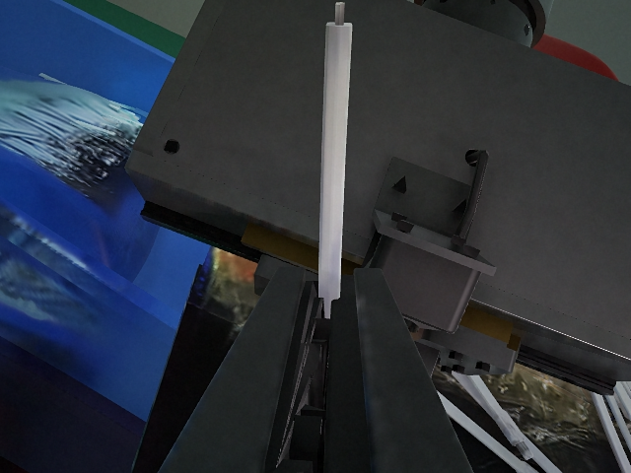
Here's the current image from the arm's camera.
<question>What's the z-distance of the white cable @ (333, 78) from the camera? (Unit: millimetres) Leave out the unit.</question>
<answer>59</answer>
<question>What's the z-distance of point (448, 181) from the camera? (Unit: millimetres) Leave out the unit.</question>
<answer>165</answer>
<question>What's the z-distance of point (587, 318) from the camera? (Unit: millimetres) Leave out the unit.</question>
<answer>160</answer>
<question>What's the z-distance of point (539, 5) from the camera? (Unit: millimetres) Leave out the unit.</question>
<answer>191</answer>
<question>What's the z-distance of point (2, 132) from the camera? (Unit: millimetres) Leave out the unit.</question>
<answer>582</answer>
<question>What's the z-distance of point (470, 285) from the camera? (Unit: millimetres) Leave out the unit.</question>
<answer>129</answer>
